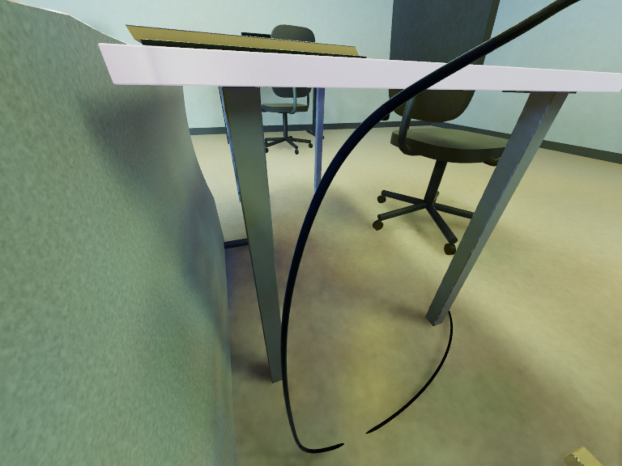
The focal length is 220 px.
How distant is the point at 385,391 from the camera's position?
0.60m

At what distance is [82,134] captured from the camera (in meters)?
0.19

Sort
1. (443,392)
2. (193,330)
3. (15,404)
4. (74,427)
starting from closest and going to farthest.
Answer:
(15,404), (74,427), (193,330), (443,392)

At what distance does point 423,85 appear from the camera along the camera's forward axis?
5.09 inches

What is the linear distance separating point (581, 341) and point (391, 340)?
2.030ft

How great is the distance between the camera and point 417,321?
78.1 centimetres

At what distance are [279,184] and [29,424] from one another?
176.6cm

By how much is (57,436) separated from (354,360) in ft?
2.14

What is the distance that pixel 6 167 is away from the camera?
0.400 feet

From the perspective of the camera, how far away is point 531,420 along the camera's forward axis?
0.55 metres

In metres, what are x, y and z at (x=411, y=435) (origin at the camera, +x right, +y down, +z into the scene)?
(0.236, 0.474, 0.526)

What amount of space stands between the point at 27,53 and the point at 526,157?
690 millimetres

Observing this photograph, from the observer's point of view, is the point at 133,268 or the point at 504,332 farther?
the point at 504,332

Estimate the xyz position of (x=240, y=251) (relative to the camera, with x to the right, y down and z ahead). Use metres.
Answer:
(-0.340, 0.088, 1.091)

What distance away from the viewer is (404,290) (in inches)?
35.33

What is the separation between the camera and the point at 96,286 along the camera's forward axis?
193 millimetres

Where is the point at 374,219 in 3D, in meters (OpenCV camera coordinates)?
(0.387, -0.081, 1.369)

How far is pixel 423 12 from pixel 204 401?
50.83 inches

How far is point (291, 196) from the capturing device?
163.5cm

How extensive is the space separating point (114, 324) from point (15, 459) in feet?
0.35

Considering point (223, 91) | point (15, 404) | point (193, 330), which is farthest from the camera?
point (193, 330)

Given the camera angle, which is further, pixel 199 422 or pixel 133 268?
pixel 199 422

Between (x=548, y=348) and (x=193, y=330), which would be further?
(x=548, y=348)
